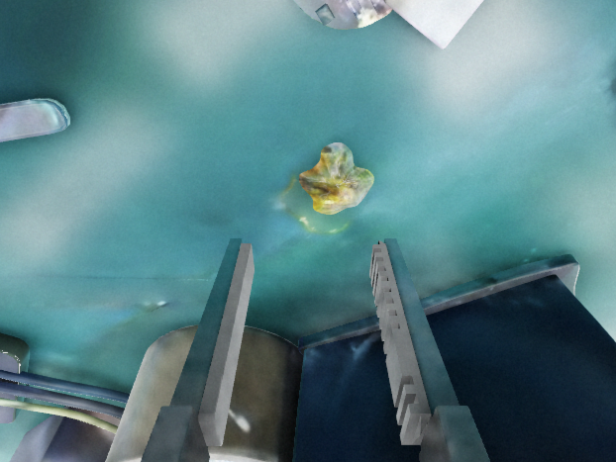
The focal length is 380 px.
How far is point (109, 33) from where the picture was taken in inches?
3.80

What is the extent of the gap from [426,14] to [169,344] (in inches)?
6.12

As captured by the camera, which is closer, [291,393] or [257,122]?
[257,122]

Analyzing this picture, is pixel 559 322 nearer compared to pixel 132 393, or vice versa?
pixel 559 322

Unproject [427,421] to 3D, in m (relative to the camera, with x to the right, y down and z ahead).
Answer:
(0.022, 0.036, 0.070)

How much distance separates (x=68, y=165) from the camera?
12.1cm

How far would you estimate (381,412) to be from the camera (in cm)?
13.3

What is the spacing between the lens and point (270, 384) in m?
0.154

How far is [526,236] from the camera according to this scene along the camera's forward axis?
0.137 meters

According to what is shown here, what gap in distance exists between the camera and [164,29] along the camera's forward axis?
0.314 ft

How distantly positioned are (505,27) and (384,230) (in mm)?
69

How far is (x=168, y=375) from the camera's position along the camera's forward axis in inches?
6.01

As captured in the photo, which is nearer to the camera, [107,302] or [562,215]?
[562,215]

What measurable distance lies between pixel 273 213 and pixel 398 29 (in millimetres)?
68

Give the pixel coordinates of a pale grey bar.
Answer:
(43, 109)

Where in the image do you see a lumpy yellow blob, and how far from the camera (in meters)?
(322, 181), 0.119 meters

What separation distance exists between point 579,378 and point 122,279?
16.4 centimetres

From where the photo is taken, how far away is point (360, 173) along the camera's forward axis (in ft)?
0.392

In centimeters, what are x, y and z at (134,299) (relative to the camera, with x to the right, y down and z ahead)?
(-7.4, 2.9, 16.0)
